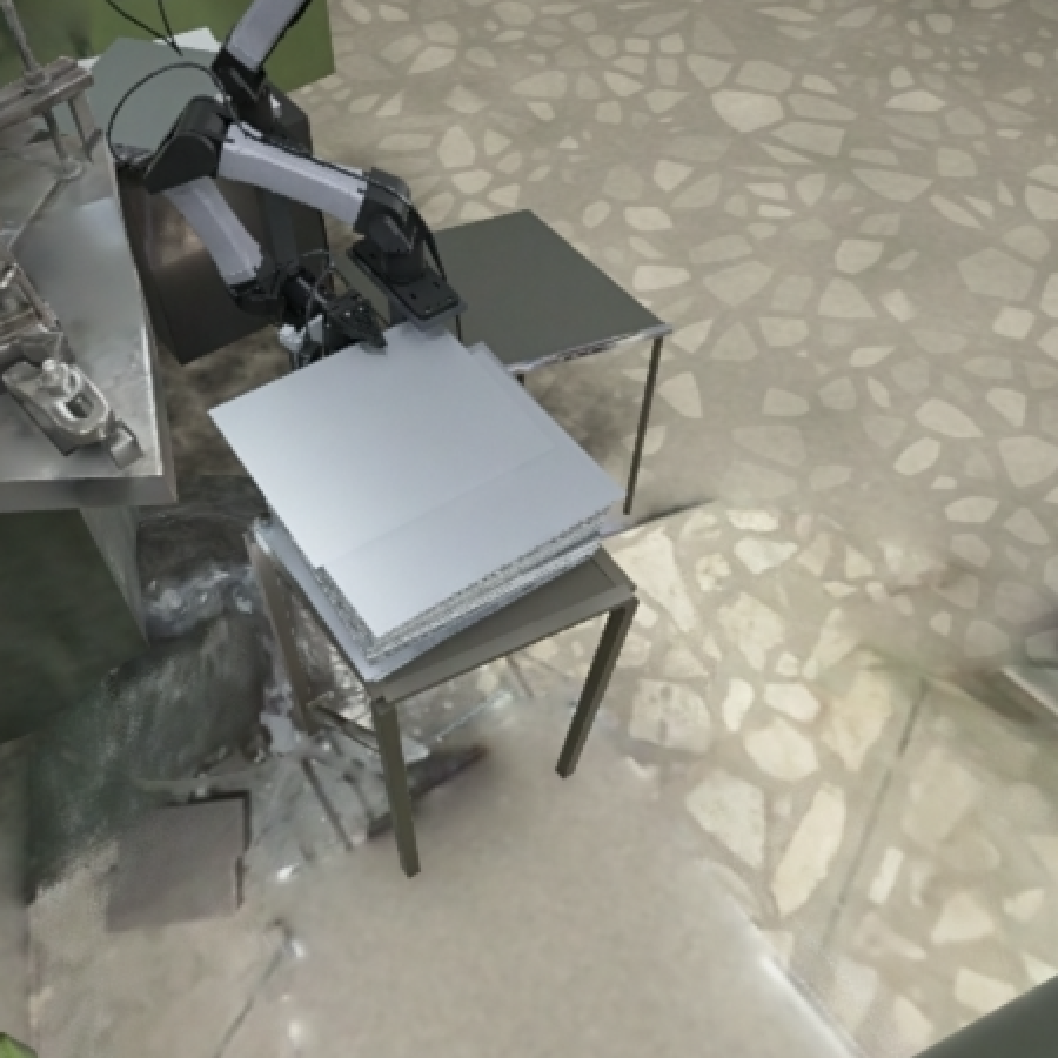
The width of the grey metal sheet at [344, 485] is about 0.37 m.
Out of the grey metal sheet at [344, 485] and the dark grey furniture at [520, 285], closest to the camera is the grey metal sheet.
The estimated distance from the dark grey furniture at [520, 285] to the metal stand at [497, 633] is 0.82 m.
